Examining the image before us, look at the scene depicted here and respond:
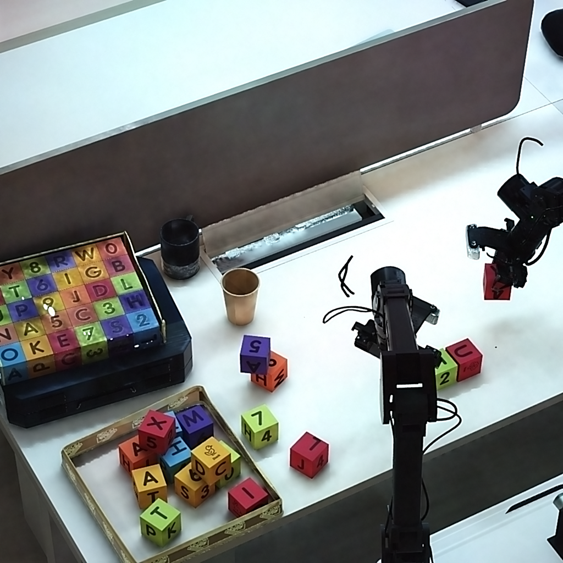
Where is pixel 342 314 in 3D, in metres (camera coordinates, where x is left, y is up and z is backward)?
(-0.119, -0.065, -3.411)

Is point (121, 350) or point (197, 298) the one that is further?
point (197, 298)

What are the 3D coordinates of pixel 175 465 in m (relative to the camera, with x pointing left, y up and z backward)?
(0.187, -0.323, -3.084)

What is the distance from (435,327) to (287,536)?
79.7 centimetres

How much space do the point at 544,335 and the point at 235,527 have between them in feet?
2.492

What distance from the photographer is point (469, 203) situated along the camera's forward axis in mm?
3639

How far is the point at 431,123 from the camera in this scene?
369.9cm

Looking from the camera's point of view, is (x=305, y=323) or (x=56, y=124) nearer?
(x=305, y=323)

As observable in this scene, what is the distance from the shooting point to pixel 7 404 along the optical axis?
10.396 feet

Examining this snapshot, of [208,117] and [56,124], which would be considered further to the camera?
[56,124]

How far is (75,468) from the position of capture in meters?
3.078

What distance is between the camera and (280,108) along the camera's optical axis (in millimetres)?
3433

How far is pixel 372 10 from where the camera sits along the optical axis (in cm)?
409.9

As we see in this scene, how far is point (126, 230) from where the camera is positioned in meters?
3.439

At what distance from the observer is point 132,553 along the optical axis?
3.009 meters

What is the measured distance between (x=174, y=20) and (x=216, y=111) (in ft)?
2.556

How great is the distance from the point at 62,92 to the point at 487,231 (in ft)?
3.643
